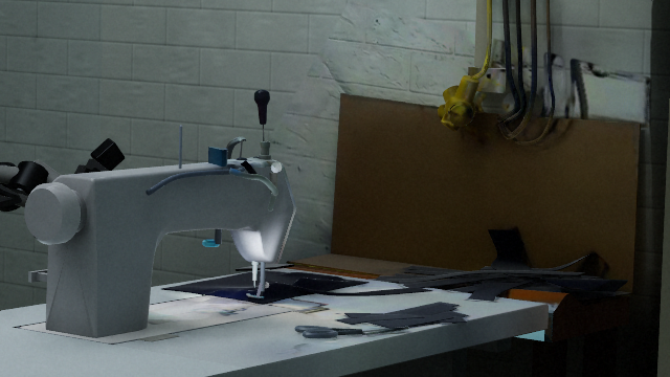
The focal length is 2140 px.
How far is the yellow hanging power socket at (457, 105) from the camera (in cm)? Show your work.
Real size ≈ 9.6 cm
Edges: (450, 129), (467, 75)
Size in the image = √((467 - 450)² + (129 - 75)²) = 57 px
Depth = focal length · real size / size in the image = 2140 · 9.6 / 57 = 360.4 cm
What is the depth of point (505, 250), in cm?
358.7
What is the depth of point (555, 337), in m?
3.304
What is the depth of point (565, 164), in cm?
353.2
